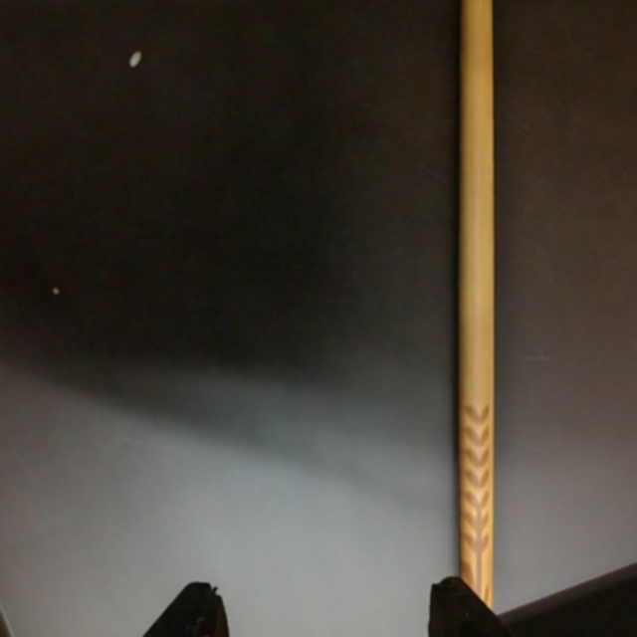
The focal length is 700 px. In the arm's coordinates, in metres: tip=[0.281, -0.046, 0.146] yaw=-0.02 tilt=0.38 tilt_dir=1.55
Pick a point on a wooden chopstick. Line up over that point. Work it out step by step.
Wooden chopstick: pixel (473, 10)
Going straight down, the gripper lands at: (332, 477)
Gap right in the picture ~ 0.033 m
Gap up in the picture ~ 0.110 m
Picture right, in the arm's axes = (cos(yaw), sin(yaw)) = (cos(-0.02), sin(-0.02)) = (1.000, -0.020)
Picture up, in the arm's axes = (-sin(yaw), cos(yaw)) = (0.020, 1.000)
Move = gap right * picture right + gap up * picture up = 0.033 * (1.000, -0.020) + 0.110 * (0.020, 1.000) = (0.035, 0.109) m
Target = tip + move = (0.281, -0.046) + (0.035, 0.109) = (0.316, 0.063) m
Length of the move = sqrt(0.035**2 + 0.109**2) = 0.114 m
Already lined up (within 0.02 m)? 0.114 >= 0.02, so no
